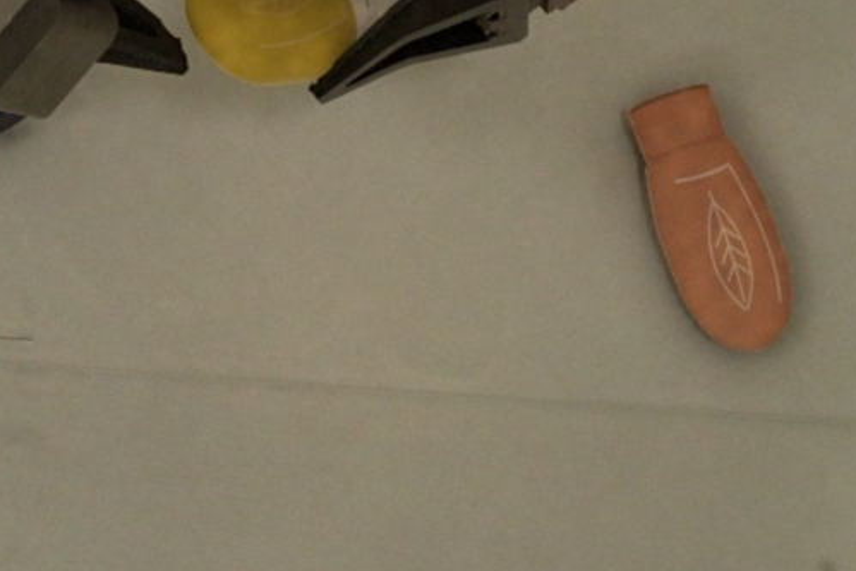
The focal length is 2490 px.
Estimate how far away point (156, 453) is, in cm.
94.3
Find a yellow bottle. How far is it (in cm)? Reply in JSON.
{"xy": [289, 9], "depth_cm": 80.5}
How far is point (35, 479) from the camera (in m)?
0.939
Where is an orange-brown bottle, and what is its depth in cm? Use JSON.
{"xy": [714, 215], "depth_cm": 94.9}
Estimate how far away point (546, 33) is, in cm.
99.7
